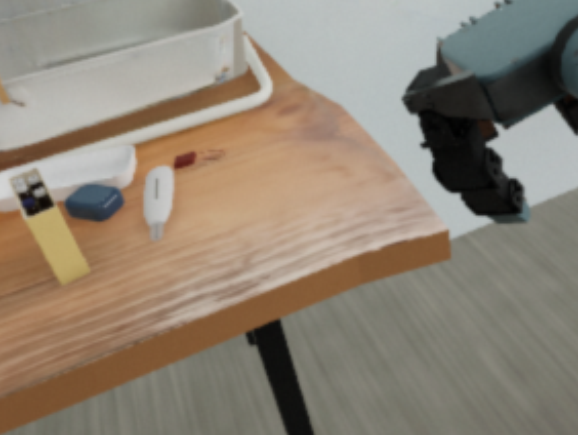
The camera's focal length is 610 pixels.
Tell me the distance from the viewpoint to the yellow medicine box at (54,230). Use cm. Leave out the unit.
=> 63.7
Which one's further back, the white tiered rack at (171,60) or the small dark blue case at (99,200)?
=> white tiered rack
Could you check which is nearer to the camera, point (50,173) or the white thermometer at (160,204)?
=> white thermometer at (160,204)
I want to know how far point (101,163) is from the camera. Use cm. Leave out the unit.
=> 85.4
Point (95,193) or point (437,93): which one is farther away from the camera?
=> point (95,193)
Estimate the camera's range to point (140,74). Use cm. Leave out the unit.
=> 86.0
